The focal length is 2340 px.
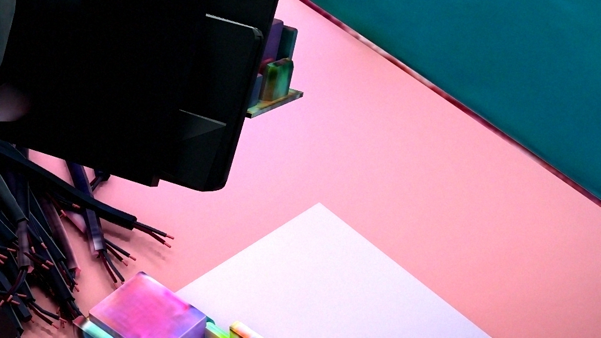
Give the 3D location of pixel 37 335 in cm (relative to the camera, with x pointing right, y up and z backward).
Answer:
(-11.9, -7.6, -106.0)

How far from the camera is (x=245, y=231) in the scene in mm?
1108

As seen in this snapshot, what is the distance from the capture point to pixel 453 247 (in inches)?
43.30

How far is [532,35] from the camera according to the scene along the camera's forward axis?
1218mm

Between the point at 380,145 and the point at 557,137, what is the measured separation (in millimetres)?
89

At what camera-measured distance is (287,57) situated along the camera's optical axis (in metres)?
0.728

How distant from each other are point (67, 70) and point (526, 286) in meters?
0.521

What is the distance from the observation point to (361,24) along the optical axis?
1.226m

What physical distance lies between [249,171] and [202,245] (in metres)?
0.054

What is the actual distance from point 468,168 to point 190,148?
1.735ft

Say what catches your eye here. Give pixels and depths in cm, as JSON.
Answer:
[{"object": "black wire", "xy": [97, 232], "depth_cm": 109.4}]

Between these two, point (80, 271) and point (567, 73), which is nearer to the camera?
point (80, 271)

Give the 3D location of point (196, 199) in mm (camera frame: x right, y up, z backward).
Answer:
(-50, -14, -1123)

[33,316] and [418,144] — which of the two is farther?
[418,144]

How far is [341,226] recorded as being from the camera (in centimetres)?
110.8

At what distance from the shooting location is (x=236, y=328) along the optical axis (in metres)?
1.027

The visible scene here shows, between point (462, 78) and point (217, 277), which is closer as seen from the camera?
point (217, 277)

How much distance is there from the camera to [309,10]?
122.4 centimetres
